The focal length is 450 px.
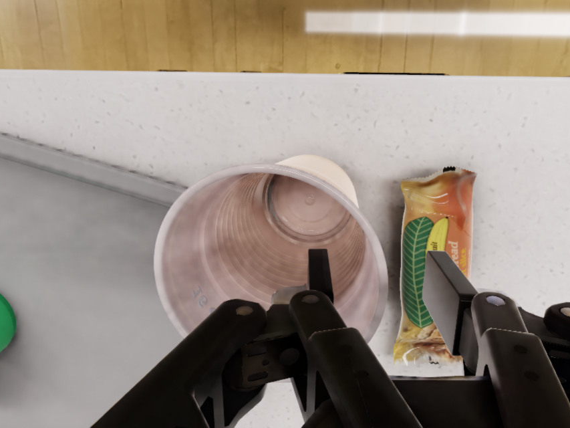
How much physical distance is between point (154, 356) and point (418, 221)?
0.220 meters

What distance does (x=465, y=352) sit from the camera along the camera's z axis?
0.429 ft

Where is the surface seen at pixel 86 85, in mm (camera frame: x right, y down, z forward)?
(-125, -81, 289)

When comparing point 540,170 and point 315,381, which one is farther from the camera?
point 540,170

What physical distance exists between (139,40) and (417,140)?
41.66 inches

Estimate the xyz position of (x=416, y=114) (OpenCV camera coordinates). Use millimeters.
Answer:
(76, -58, 256)

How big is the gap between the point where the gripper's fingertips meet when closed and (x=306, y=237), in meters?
0.121

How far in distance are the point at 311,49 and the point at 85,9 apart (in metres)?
0.580

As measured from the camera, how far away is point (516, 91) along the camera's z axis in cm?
24.2

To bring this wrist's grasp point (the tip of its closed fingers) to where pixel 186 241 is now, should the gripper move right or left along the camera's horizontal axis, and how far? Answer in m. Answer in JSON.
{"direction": "left", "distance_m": 0.077}

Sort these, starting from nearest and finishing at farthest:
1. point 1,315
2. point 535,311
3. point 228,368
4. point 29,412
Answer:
point 228,368 < point 535,311 < point 1,315 < point 29,412

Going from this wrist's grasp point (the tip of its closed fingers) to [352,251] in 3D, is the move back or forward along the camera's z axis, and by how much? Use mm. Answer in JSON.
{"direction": "forward", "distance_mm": 67}

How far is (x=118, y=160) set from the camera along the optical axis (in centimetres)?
30.1

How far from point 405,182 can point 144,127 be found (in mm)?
167

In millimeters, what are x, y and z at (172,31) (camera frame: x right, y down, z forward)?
(-278, -449, 1117)

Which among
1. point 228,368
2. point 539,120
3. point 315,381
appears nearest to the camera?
point 315,381

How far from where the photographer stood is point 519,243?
267 millimetres

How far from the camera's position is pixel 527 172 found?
0.832ft

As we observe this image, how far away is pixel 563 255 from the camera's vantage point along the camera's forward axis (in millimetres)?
264

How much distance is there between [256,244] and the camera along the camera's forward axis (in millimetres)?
260

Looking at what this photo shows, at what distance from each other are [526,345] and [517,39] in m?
1.080

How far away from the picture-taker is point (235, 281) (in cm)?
22.7

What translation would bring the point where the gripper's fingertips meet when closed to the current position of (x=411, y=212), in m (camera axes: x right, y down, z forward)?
(0.037, -0.023, 0.077)

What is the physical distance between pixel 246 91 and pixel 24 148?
0.476 ft

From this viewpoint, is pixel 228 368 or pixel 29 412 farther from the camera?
pixel 29 412

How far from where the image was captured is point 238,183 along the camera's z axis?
216mm

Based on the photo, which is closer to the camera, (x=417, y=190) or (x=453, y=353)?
(x=453, y=353)
